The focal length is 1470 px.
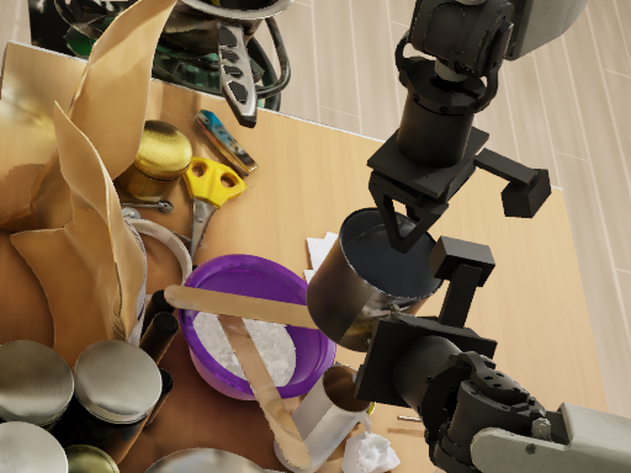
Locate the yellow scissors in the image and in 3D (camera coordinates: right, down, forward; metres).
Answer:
(203, 210), at (-0.112, -0.027, 1.474)

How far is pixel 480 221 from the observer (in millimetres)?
1645

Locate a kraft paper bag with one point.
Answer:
[97, 261]

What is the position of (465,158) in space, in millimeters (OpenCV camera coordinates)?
(124, -65, 1210)

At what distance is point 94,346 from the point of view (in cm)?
120.2

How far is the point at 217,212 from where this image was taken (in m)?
1.488

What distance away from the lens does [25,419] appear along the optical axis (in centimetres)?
113.6

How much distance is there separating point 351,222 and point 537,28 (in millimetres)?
228

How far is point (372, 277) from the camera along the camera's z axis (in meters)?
1.320

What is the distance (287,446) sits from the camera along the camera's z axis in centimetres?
124.2

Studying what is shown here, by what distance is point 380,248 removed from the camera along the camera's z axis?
1.295 m

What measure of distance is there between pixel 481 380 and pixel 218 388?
0.383 meters

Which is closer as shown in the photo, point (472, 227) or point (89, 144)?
point (89, 144)

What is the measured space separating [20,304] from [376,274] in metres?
0.321

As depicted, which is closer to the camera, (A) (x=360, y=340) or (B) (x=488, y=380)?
(B) (x=488, y=380)

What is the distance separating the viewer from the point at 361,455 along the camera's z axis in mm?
1350

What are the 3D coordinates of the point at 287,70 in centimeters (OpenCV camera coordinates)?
(-3.3, -19.9, 175.9)

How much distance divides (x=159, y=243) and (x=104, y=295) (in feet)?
0.602

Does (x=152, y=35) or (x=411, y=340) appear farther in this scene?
(x=152, y=35)
